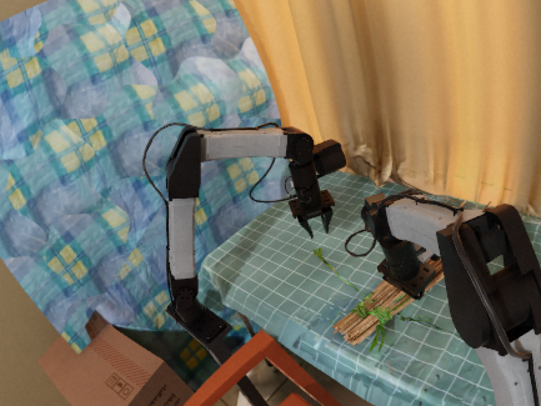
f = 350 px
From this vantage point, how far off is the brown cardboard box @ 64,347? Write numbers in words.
one thousand forty-five millimetres
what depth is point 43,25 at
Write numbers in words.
seven hundred eighty-nine millimetres
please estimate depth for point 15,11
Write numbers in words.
eight hundred twenty-six millimetres
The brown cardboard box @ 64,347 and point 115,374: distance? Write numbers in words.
three hundred twenty-one millimetres
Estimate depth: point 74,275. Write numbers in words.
one thousand one millimetres
